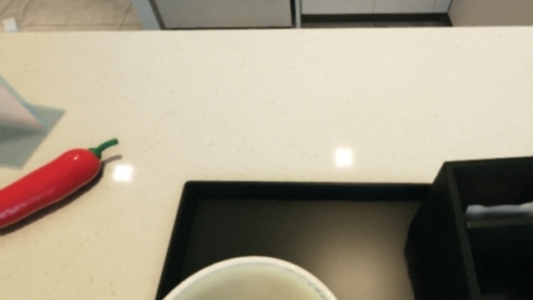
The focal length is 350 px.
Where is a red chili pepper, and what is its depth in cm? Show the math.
Position in the image: (21, 192)
Opposite edges: (47, 163), (66, 195)
Span in pixels = sqrt((66 - 47)**2 + (195 - 163)**2) = 37 px
True span ~ 2.8 cm
Depth = focal length * true span / span in pixels = 350 * 2.8 / 37 = 26.5 cm
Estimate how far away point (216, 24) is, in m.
1.60
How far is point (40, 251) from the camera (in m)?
0.26
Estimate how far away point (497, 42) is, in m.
0.40
